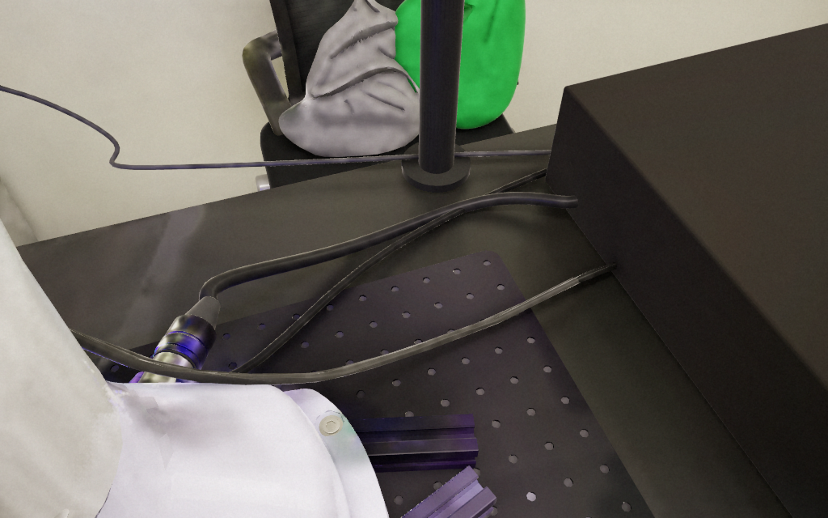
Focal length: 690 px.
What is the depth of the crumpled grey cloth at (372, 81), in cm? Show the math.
True span ≈ 22.0 cm
Edges: (332, 156), (395, 39)
Span in pixels = √((395 − 332)² + (156 − 39)²) = 133 px
Distance from the camera = focal length × true span / span in pixels = 690 × 22.0 / 133 = 114.1 cm
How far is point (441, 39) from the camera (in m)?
0.50
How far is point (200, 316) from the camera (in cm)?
39.9
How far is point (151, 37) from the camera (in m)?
1.25
